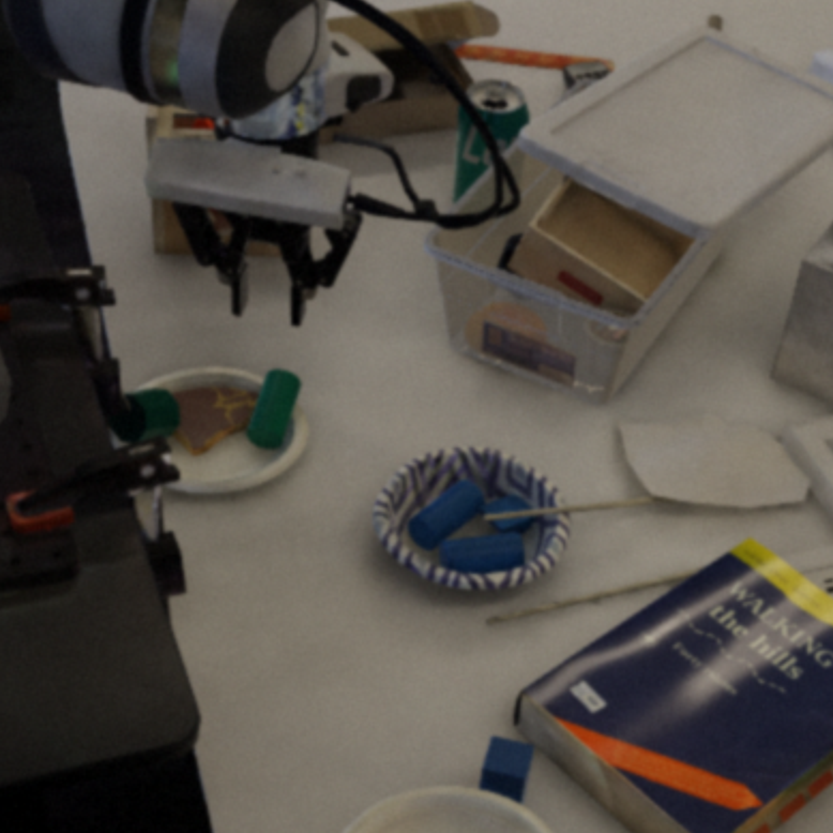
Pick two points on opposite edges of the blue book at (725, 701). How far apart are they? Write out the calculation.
Physical span ≈ 18.4 cm
Opposite edges: (648, 606), (808, 802)
Span in pixels = √((808 - 648)² + (802 - 606)²) = 253 px
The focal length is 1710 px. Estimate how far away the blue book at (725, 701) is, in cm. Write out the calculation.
Depth = focal length × physical span / span in pixels = 1710 × 18.4 / 253 = 124.4 cm
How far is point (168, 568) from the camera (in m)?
1.151
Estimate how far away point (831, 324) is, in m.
1.446
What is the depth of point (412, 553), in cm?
126.2
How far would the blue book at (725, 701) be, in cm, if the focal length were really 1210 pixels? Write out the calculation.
Depth = focal length × physical span / span in pixels = 1210 × 18.4 / 253 = 88.0 cm
